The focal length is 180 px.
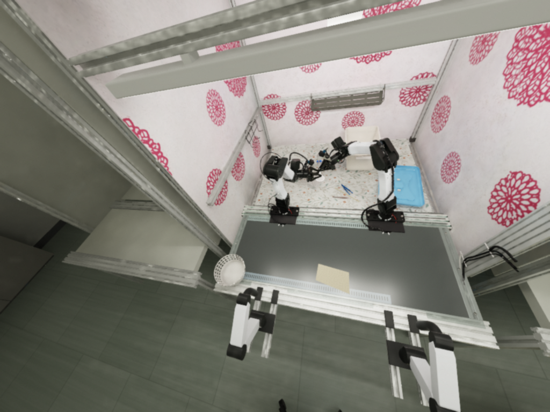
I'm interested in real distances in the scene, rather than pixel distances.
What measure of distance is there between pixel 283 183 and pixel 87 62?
3.706 feet

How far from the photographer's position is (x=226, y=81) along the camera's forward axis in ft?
3.465

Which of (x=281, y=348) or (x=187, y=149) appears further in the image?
(x=281, y=348)

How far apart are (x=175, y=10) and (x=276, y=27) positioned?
712 millimetres

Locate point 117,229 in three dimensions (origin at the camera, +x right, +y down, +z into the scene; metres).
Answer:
(-1.308, 0.194, 1.506)

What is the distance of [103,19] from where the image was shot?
1.614ft

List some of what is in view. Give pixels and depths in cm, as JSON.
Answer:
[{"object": "white perforated container", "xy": [233, 274], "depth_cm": 106.2}]

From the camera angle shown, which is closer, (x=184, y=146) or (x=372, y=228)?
(x=184, y=146)

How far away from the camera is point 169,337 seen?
163.2 cm

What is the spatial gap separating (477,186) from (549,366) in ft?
4.395

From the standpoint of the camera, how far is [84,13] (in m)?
0.453

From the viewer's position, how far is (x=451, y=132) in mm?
1005

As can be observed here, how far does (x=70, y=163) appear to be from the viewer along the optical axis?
4.731 ft

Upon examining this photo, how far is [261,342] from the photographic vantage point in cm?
147.3

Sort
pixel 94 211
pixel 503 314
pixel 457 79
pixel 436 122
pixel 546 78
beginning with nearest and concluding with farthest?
1. pixel 546 78
2. pixel 457 79
3. pixel 436 122
4. pixel 503 314
5. pixel 94 211

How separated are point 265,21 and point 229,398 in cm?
200.8

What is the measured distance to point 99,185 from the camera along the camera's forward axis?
163.0 centimetres

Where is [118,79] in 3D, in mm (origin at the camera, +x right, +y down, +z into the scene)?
(-384, -310, 445)
